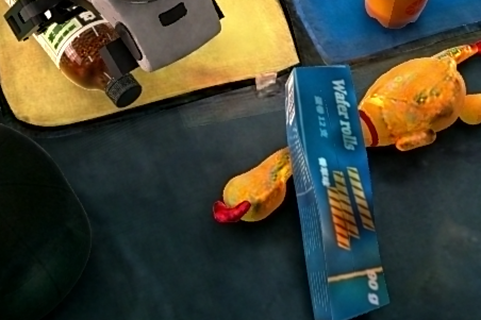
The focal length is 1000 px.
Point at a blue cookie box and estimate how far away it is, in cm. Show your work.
Position in the image: (331, 255)
Opposite edges: (314, 67), (353, 317)
Apparent size = sqrt((353 - 314)^2 + (317 - 67)^2) = 253 px
True size ≈ 20.9 cm
Depth = focal length * true size / apparent size = 1000 * 20.9 / 253 = 82.6 cm
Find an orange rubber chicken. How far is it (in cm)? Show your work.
Position in the image: (414, 86)
Opposite edges: (424, 57), (451, 124)
Apparent size = sqrt((451 - 424)^2 + (124 - 57)^2) = 72 px
True size ≈ 6.6 cm
Depth = focal length * true size / apparent size = 1000 * 6.6 / 72 = 91.7 cm
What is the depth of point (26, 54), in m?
0.942
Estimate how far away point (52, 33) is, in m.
0.894
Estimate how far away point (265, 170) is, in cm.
85.9
